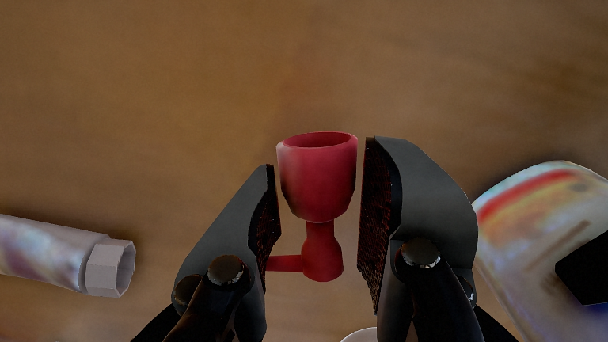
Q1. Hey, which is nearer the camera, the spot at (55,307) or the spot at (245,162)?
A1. The spot at (245,162) is nearer.

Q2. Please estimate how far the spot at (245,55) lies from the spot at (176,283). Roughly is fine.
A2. Best guess: 12 cm.

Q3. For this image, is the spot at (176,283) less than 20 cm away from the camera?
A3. yes

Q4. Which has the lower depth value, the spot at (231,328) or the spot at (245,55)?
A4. The spot at (231,328) is in front.

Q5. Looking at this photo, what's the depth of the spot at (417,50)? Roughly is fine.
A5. Depth: 18 cm.

